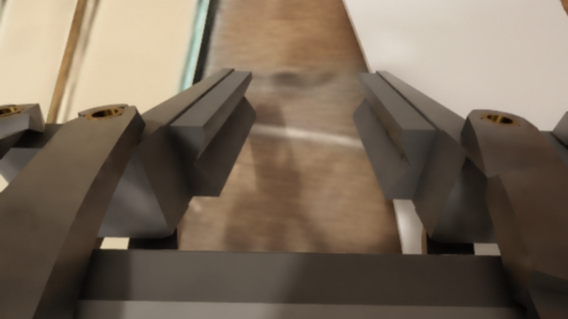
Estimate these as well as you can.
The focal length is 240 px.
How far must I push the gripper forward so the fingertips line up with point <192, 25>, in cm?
Point <192, 25>: 5.2 cm.

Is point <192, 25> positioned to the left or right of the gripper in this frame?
Hmm, left.

